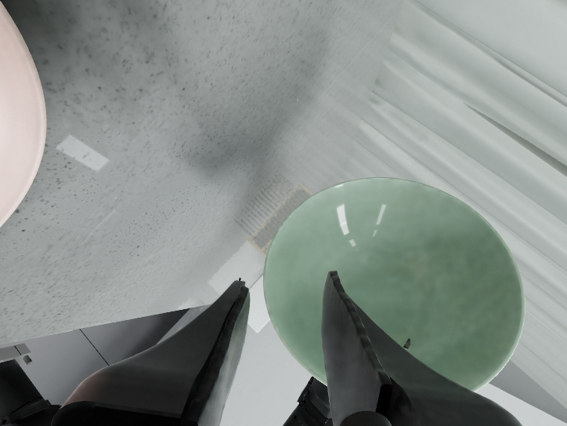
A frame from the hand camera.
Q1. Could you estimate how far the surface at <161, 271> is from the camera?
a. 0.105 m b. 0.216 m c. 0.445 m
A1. c. 0.445 m

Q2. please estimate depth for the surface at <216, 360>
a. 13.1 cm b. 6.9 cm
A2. b. 6.9 cm

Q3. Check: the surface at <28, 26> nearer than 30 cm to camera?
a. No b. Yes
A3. b. Yes

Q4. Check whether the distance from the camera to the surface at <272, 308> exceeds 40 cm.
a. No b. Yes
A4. a. No

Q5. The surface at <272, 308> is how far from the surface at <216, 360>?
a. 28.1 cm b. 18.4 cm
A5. b. 18.4 cm

